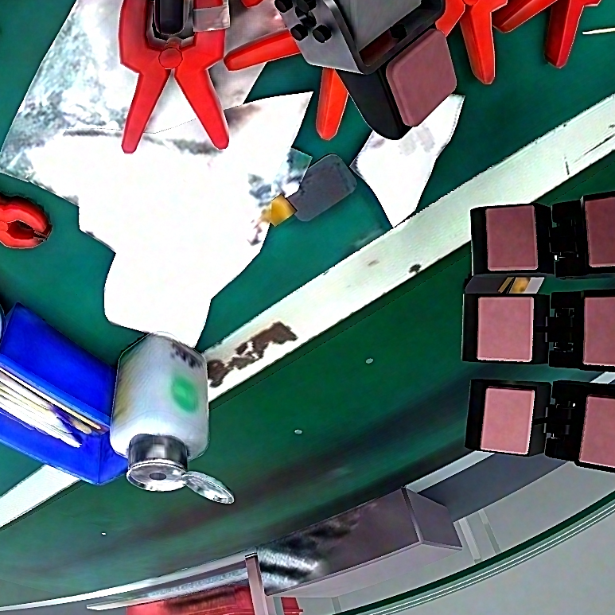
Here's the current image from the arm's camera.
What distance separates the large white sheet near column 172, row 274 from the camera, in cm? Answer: About 23.4 centimetres.
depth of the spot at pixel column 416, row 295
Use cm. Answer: 28.9 centimetres.
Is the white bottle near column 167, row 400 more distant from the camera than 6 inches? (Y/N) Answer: Y
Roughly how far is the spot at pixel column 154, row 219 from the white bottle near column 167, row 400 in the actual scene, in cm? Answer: About 9.9 centimetres.
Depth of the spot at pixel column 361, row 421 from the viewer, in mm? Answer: 391 millimetres, roughly.
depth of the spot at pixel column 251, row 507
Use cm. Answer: I'd say 49.2 centimetres.
